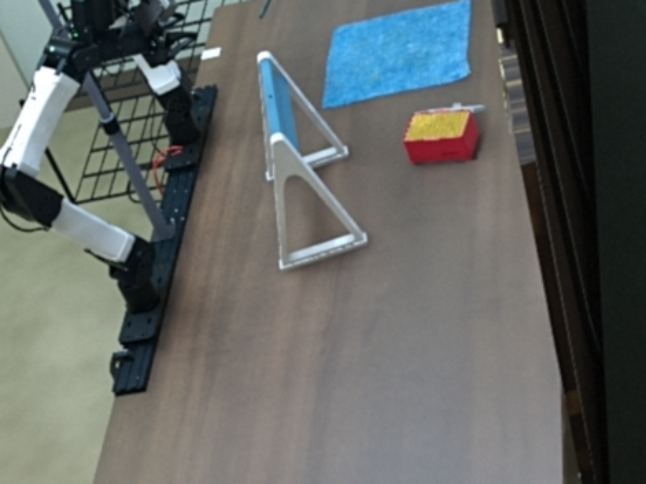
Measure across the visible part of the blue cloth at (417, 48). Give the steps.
True size ≈ 30.9 cm
Endpoints: (326, 68), (468, 38)
Apparent size = √((468 - 326)² + (68 - 38)²) = 145 px
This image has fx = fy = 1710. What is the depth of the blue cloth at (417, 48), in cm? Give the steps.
Depth = focal length · true size / apparent size = 1710 · 30.9 / 145 = 364.4 cm
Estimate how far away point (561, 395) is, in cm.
269.0
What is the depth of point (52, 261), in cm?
471.5
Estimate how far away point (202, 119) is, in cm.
356.9
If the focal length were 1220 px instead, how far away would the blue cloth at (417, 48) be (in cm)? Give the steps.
Depth = focal length · true size / apparent size = 1220 · 30.9 / 145 = 260.0 cm
